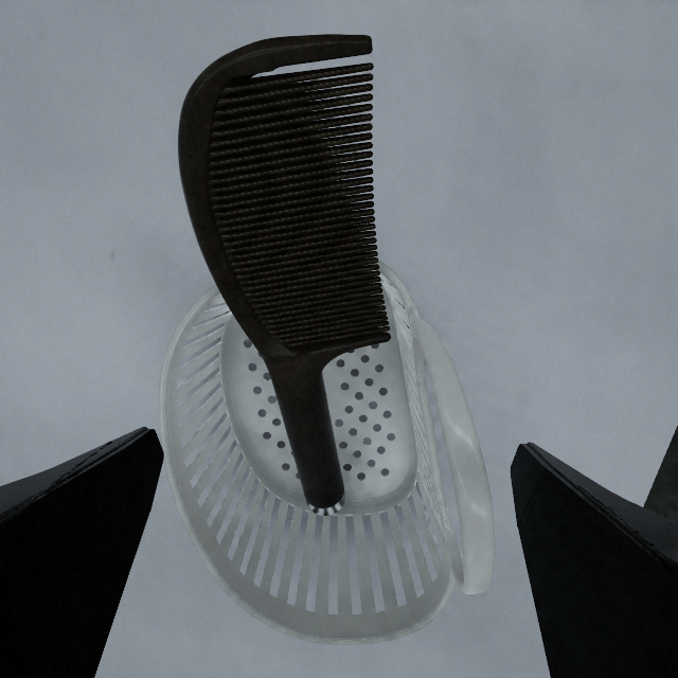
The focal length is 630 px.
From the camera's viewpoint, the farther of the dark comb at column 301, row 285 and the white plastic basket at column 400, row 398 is the white plastic basket.
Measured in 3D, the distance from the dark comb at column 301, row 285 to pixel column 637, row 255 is 7.1 inches.
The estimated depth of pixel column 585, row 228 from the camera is 11.5 inches.
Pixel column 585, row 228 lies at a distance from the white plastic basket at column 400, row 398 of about 4.6 inches.
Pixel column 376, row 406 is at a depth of 12.0 inches.
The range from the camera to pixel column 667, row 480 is 38.7 inches.
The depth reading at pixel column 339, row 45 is 5.6 inches.
